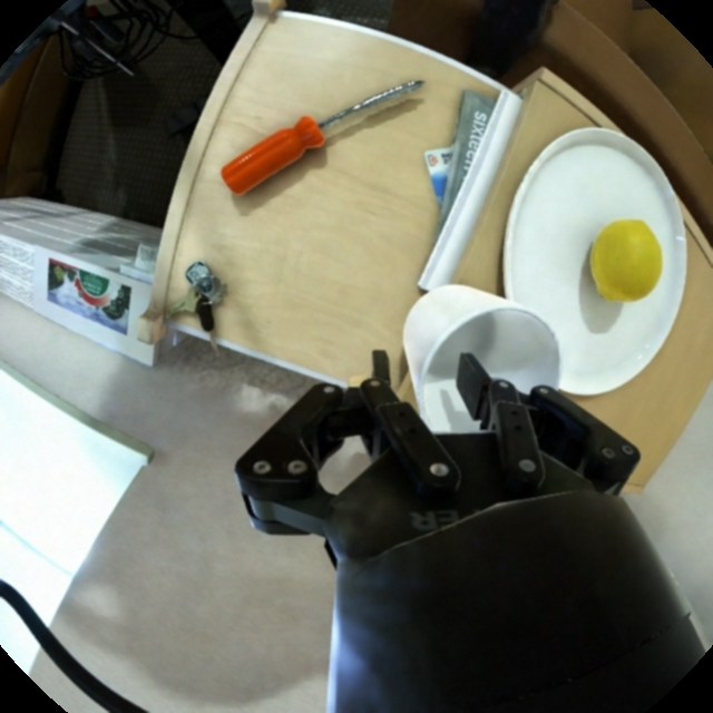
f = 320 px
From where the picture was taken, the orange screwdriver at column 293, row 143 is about 20 centimetres away.
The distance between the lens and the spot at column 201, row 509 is 25 centimetres.
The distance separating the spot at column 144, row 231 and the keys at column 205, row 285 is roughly 58 centimetres.
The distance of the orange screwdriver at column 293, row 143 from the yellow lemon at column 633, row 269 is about 28 centimetres.
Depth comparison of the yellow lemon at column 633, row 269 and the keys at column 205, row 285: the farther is the keys.
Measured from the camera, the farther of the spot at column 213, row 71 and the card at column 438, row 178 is the spot at column 213, row 71.
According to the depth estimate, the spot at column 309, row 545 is 26 centimetres from the camera.
